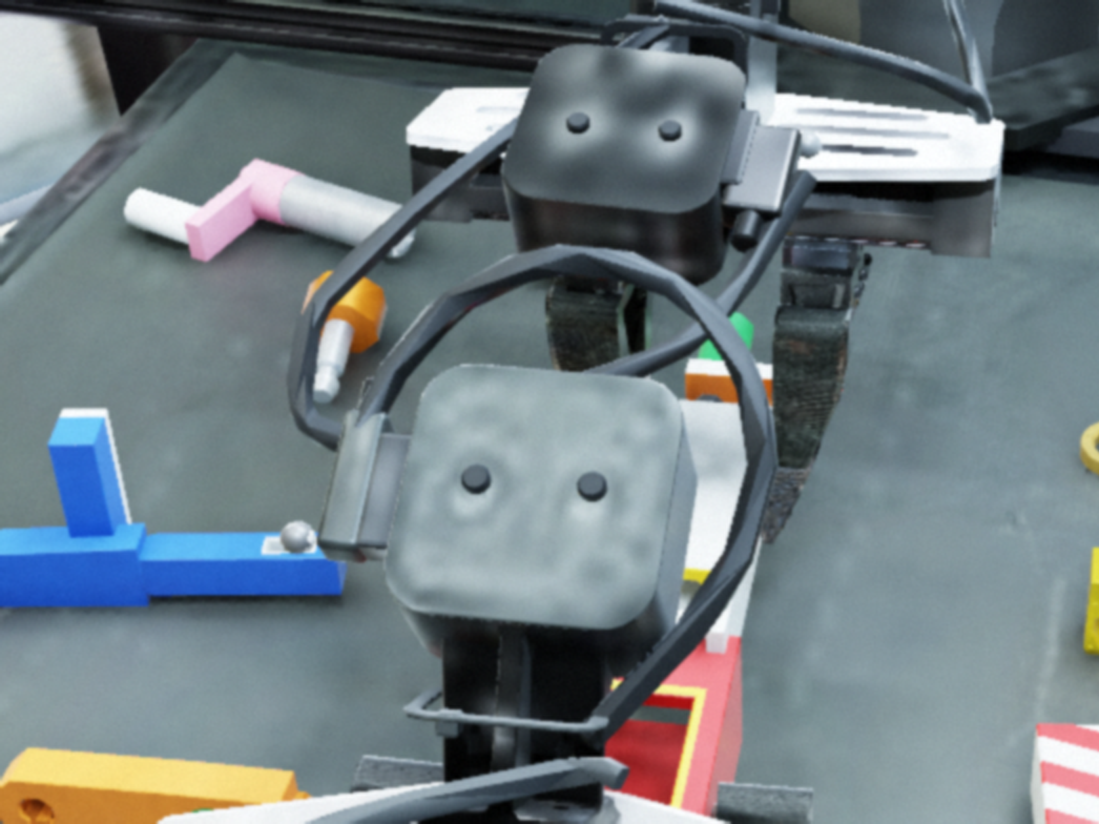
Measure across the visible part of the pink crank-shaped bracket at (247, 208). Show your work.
Real span ≈ 9.2 cm
Edge pixels: (126, 221), (370, 196)
Span in the image = √((370 - 126)² + (221 - 196)²) = 245 px
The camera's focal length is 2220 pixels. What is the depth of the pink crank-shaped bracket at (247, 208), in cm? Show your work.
Distance from the camera = focal length × real span / span in the image = 2220 × 9.2 / 245 = 83.4 cm
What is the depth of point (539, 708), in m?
0.379
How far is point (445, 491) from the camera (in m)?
0.378
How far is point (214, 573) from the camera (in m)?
0.645
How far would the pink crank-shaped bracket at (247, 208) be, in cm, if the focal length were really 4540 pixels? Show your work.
Distance from the camera = focal length × real span / span in the image = 4540 × 9.2 / 245 = 170.5 cm
